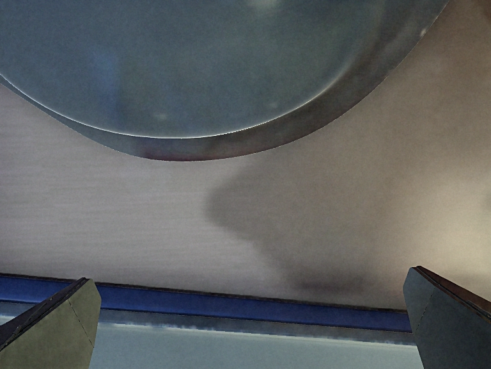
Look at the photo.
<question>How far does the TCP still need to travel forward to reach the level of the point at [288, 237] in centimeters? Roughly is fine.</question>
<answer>The fingertips would draw level with the point at [288, 237] after a forward move of 4 cm.</answer>
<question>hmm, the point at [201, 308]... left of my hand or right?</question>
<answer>The side of the gripper that the point at [201, 308] is on is the left.</answer>
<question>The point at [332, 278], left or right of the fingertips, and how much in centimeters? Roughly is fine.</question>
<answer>The left/right displacement of the point at [332, 278] relative to the tool tip is 4 cm to the right.</answer>
